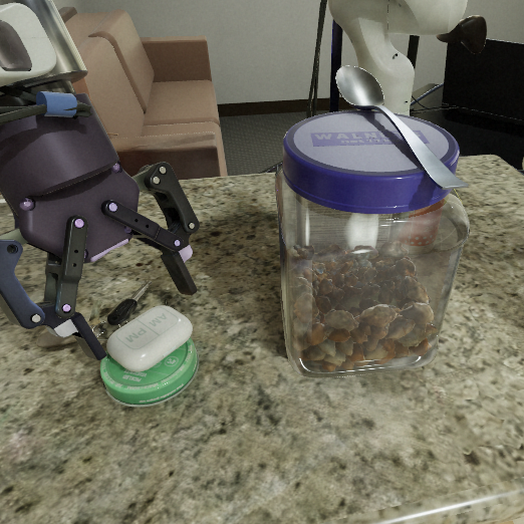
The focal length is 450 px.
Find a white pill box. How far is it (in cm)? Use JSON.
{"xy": [167, 325], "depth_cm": 34.3}
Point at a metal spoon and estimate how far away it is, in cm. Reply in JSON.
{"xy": [363, 85], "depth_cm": 34.9}
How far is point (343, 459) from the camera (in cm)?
30.1
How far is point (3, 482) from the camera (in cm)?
28.6
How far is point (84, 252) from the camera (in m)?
0.30
